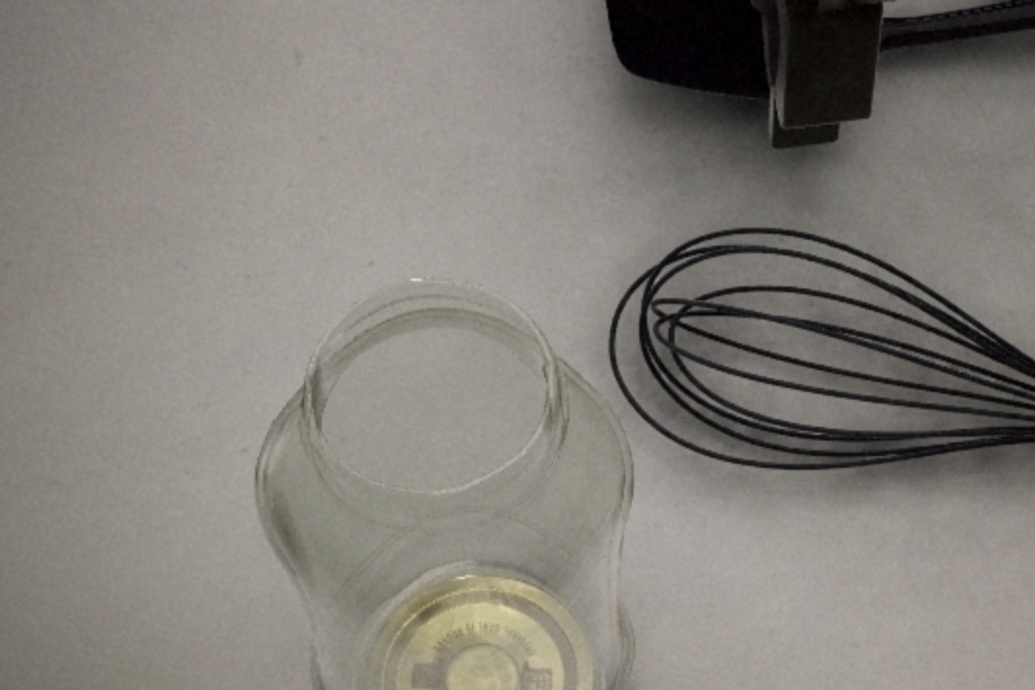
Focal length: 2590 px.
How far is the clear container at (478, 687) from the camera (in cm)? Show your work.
Physical size: about 8.3 cm
Opposite edges: (296, 593), (633, 490)
Size in pixels = sqrt((633 - 296)^2 + (593 - 490)^2) = 352 px
Depth = focal length * physical size / size in pixels = 2590 * 8.3 / 352 = 61.1 cm
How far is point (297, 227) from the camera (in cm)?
81.4
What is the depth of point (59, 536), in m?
0.760
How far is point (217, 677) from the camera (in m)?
0.741
